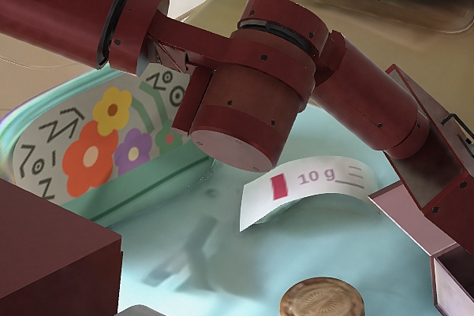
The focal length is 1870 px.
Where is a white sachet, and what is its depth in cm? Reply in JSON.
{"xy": [360, 184], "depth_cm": 157.4}
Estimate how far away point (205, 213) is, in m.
1.597
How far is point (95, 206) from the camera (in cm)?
156.6
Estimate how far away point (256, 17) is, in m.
1.194
